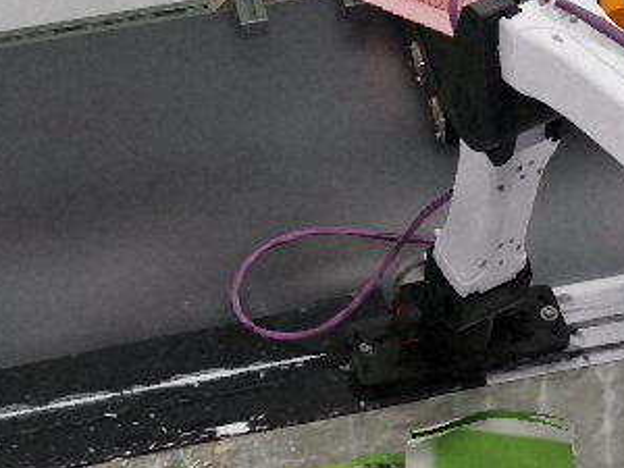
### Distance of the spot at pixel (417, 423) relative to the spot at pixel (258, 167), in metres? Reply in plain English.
The distance separating the spot at pixel (258, 167) and the spot at pixel (417, 423) is roughly 0.34 meters.

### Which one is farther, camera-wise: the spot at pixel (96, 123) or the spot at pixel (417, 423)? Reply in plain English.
Ranking the spot at pixel (96, 123) and the spot at pixel (417, 423) by depth, the farther comes out as the spot at pixel (96, 123).

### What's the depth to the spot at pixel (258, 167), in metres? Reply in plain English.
The spot at pixel (258, 167) appears at a camera distance of 1.50 meters.

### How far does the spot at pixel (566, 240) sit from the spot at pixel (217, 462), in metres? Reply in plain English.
Between the spot at pixel (217, 462) and the spot at pixel (566, 240), the distance is 0.41 meters.

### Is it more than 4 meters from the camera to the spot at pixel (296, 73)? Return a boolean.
False

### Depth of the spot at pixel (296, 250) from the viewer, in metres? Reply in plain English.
The spot at pixel (296, 250) sits 1.44 meters from the camera.

